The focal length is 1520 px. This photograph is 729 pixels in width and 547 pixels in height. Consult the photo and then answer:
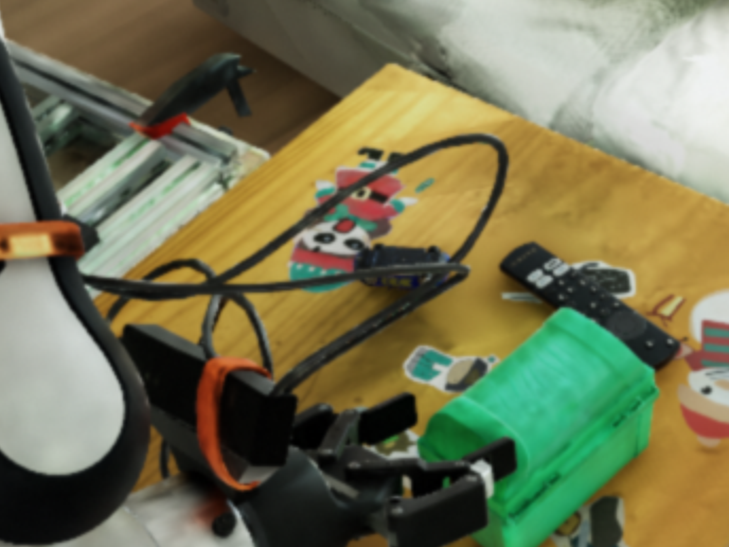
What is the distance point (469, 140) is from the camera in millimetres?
665

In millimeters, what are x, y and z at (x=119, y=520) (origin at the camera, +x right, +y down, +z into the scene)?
(-118, 120, 770)

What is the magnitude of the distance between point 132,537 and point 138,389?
0.096 metres

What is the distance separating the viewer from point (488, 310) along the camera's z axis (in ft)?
3.627

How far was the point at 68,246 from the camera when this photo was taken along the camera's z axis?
70.4 centimetres

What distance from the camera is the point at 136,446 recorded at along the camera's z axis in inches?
27.31

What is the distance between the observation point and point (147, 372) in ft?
2.704

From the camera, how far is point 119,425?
2.236 feet

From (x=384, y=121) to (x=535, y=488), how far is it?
0.452m

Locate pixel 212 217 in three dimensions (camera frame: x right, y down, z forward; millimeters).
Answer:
(-119, -45, 1219)

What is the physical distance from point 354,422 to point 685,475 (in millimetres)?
227

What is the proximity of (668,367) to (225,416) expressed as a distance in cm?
39.1

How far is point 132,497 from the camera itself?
0.792 meters

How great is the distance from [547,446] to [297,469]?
16.8 centimetres

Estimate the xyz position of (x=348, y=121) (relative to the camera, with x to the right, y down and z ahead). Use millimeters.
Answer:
(-13, -127, 1281)

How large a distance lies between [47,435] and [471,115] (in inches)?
26.56

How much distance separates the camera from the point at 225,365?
76.4cm

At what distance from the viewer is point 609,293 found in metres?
1.079
